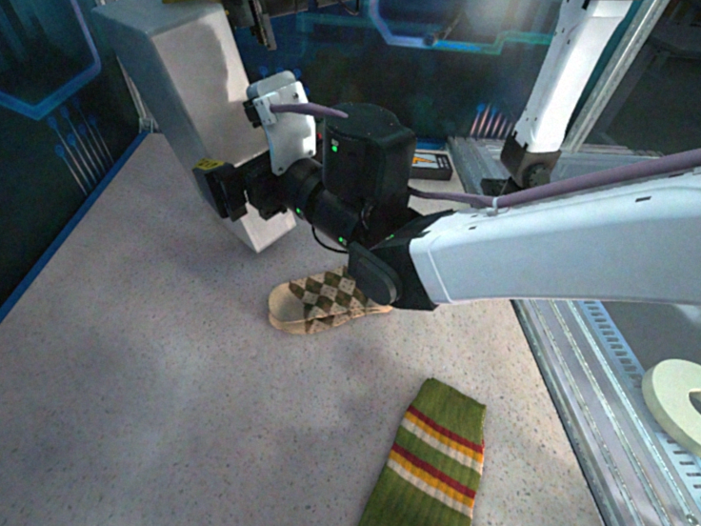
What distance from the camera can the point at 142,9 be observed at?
35.1 centimetres

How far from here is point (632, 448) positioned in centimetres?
40.0

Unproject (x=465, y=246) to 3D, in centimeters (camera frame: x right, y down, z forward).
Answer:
(7.3, -1.1, 21.8)

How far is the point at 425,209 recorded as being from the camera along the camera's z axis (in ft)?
2.220

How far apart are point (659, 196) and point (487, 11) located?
0.748m

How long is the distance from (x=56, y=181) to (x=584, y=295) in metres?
0.728

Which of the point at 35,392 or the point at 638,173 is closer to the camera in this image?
the point at 638,173

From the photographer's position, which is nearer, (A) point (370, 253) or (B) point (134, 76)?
(A) point (370, 253)

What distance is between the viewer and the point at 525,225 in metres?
0.187

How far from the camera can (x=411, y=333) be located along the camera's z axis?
482 mm

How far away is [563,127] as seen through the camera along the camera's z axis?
1.687ft

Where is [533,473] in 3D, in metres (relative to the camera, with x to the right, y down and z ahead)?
(0.199, 0.228, 0.376)

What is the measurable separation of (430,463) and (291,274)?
12.33 inches

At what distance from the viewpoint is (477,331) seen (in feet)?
1.620

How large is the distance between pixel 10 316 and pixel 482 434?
0.609m

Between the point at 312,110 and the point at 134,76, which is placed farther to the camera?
the point at 134,76

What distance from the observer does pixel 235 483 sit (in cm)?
35.0
